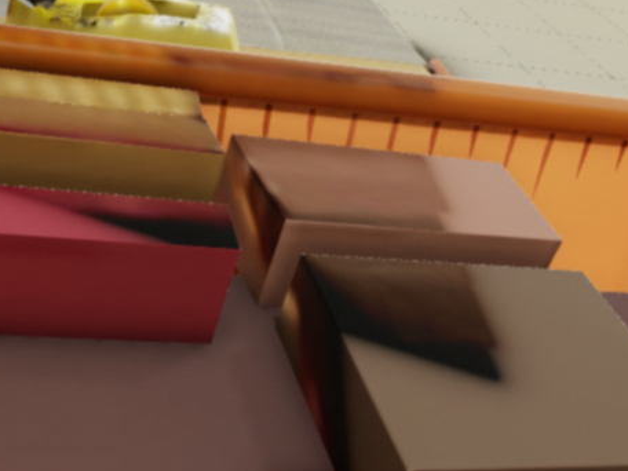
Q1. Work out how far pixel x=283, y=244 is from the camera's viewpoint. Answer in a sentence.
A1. It's about 15.4in away.

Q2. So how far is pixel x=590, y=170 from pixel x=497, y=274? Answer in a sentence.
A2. They're about 6.2in apart.

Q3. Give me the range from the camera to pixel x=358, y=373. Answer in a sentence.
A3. That's 13.0in.

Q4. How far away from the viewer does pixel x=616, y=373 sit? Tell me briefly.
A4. Roughly 14.7in.

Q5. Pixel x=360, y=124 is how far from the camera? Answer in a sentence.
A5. I'd say 19.1in.

